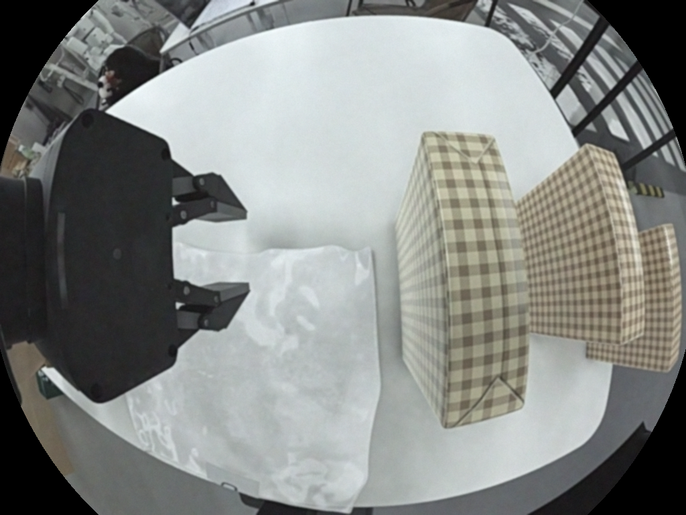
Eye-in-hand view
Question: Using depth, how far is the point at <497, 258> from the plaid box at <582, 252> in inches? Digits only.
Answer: 3.4

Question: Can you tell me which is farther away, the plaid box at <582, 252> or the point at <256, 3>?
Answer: point at <256, 3>

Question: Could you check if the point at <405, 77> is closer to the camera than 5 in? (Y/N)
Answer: N

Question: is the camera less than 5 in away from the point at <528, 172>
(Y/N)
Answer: N

